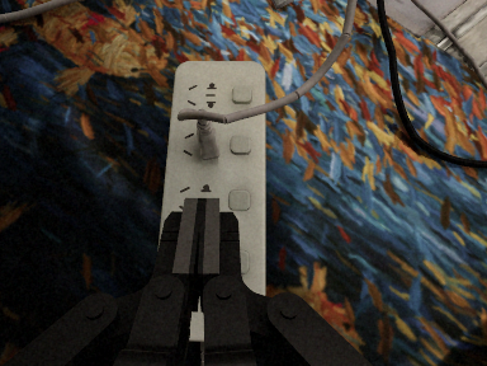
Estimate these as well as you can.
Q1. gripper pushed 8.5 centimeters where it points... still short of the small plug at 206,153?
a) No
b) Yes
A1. b

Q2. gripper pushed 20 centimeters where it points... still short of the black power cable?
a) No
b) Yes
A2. a

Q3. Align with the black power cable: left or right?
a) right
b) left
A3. a

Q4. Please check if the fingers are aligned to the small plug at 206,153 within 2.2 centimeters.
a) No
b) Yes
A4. a

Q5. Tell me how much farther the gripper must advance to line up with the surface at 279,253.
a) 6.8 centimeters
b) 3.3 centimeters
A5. a

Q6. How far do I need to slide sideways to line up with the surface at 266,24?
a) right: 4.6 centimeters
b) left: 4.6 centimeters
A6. a

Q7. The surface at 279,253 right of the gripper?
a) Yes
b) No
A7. a

